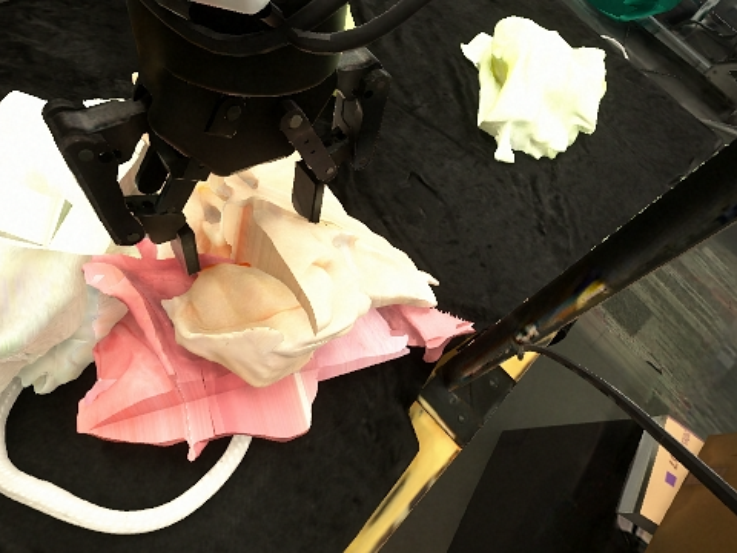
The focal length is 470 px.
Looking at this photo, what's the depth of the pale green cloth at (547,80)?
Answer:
approximately 508 mm
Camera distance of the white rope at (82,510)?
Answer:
approximately 295 mm
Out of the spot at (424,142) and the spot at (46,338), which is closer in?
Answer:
the spot at (46,338)
